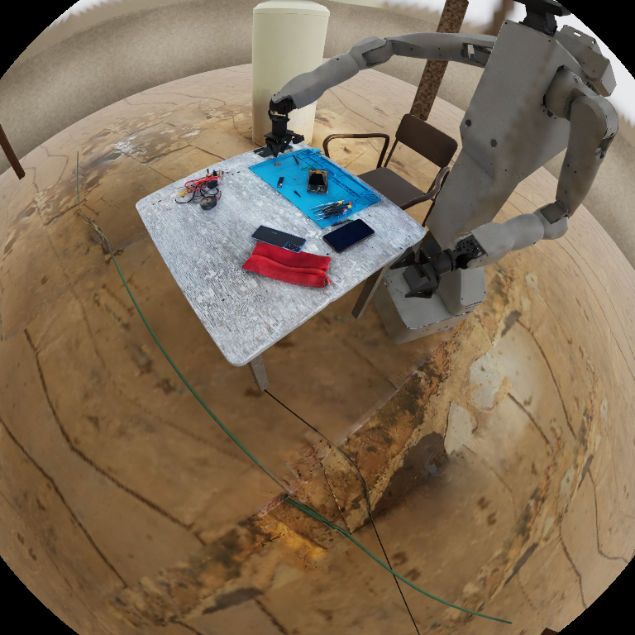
nearer the camera, the smartphone at (x=356, y=229) or the red zip pouch at (x=265, y=264): the red zip pouch
the blue edged black slab at (x=279, y=239)-the blue silicone repair mat at (x=362, y=199) closer to camera: the blue edged black slab
line length the red zip pouch at (x=265, y=264) to the blue edged black slab at (x=279, y=239): 11.3 cm
